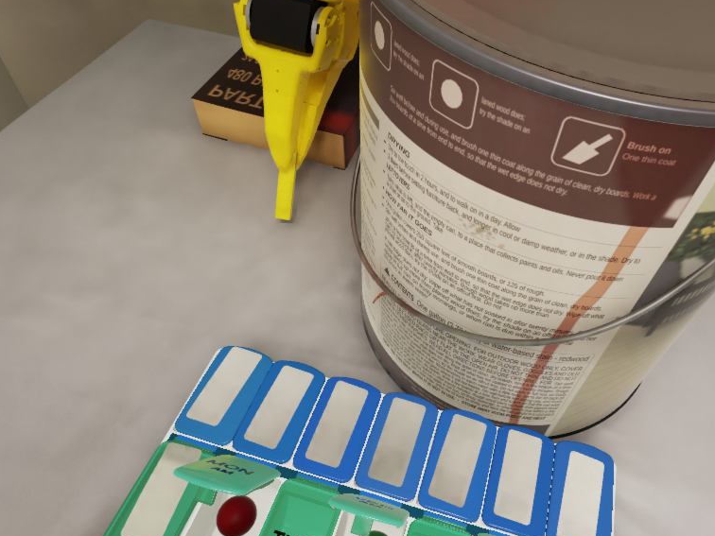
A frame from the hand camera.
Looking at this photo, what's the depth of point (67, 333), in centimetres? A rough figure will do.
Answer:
31 centimetres
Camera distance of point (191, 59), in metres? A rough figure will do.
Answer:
0.46 metres
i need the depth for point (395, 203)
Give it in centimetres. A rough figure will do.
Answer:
19 centimetres
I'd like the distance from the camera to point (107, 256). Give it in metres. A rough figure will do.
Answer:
0.34 metres
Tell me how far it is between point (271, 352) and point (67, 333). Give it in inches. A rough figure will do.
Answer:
4 inches
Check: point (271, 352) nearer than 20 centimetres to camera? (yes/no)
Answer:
No
